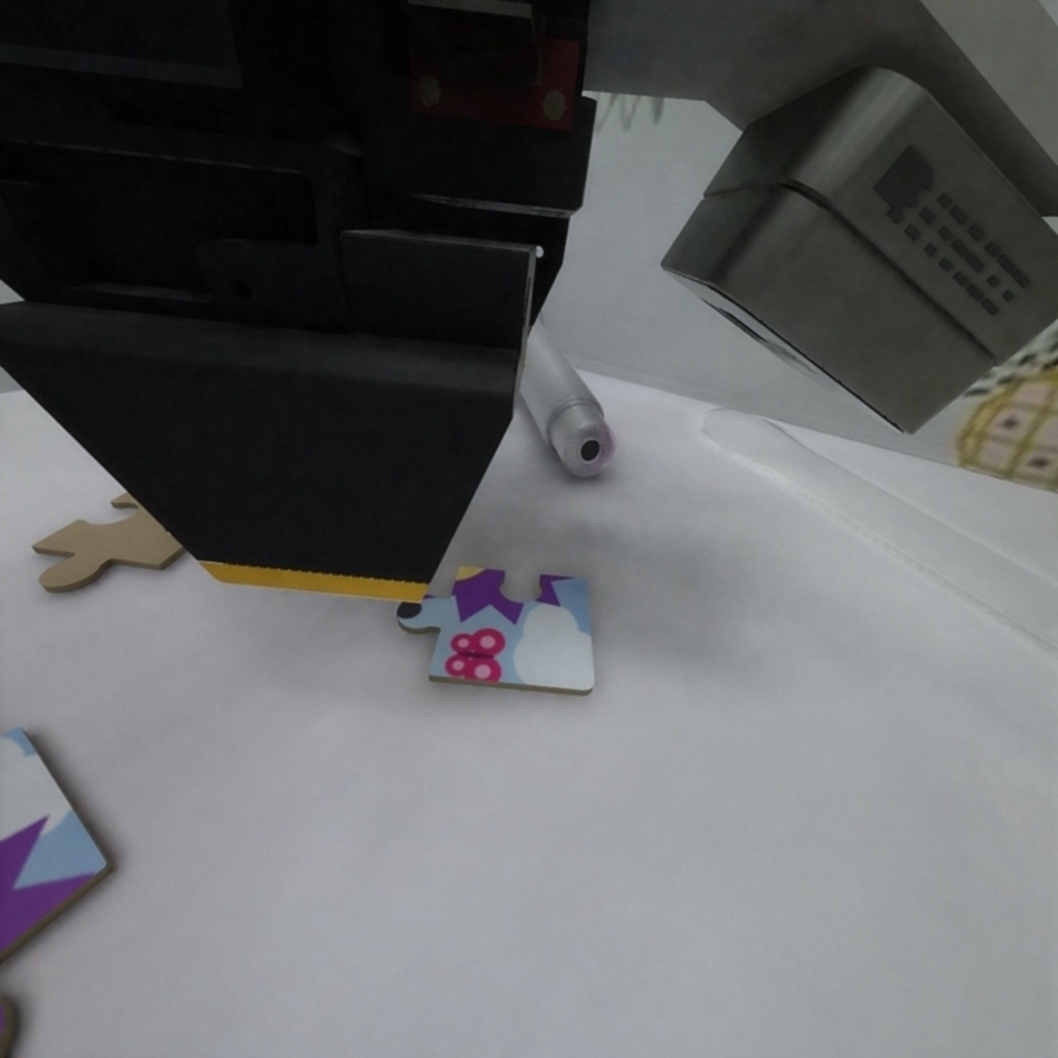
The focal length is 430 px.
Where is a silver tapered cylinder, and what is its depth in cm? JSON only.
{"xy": [576, 436], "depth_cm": 18.7}
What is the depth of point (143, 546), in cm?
13.7
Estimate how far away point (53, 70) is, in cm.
3.0
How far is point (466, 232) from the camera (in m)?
0.090
